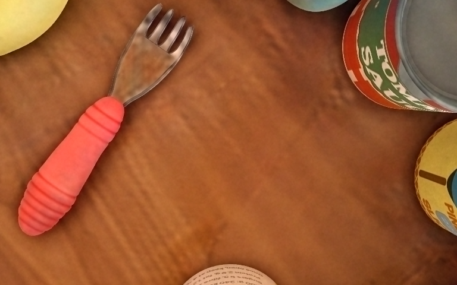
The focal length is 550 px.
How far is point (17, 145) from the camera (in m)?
0.279
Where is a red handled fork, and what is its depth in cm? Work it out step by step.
Position in the image: (52, 194)
Edge pixels: (23, 232), (157, 45)
Span in the image = √((157 − 23)² + (232 − 45)²) = 230 px
True span ≈ 11.4 cm
Distance from the camera = focal length × true span / span in the image = 550 × 11.4 / 230 = 27.3 cm
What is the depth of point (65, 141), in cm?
26.7
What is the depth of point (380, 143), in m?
0.287
